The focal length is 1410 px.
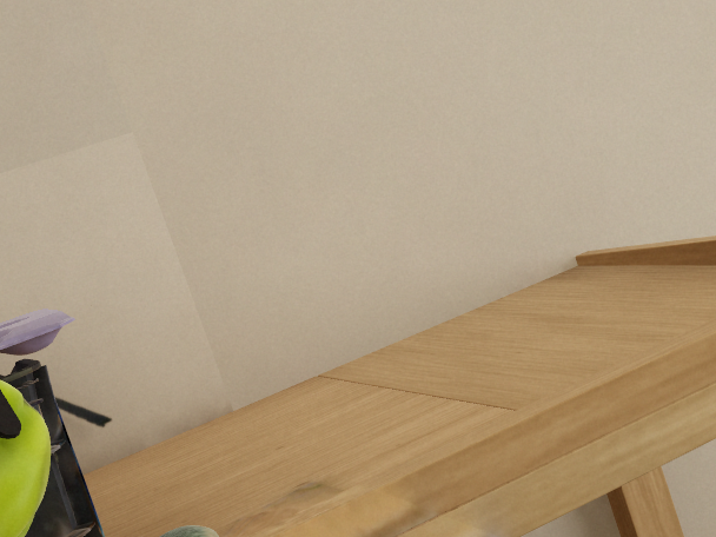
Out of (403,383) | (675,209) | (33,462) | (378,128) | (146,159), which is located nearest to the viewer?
(33,462)

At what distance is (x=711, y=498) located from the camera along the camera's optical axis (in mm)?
2075

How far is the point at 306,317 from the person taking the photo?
1.830 meters

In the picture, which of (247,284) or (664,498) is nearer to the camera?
(247,284)

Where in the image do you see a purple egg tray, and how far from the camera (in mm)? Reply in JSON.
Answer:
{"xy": [8, 340], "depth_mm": 1080}

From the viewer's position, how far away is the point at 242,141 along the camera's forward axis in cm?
180.8

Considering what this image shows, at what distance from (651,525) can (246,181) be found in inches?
29.38

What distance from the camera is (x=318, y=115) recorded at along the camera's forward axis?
1.853 meters

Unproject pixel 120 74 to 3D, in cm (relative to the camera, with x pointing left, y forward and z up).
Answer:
(29.0, 174.9, 23.8)

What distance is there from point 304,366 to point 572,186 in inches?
19.08

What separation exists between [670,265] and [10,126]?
0.839m

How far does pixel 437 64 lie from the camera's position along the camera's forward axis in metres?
1.928

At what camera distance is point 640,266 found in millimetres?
1859

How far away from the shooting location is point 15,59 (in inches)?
66.91

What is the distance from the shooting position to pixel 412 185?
1.903 m

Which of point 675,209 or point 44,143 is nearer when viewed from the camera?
point 44,143

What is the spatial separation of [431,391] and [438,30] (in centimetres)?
59.6

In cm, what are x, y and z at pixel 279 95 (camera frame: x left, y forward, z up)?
(10.1, 183.2, 22.3)
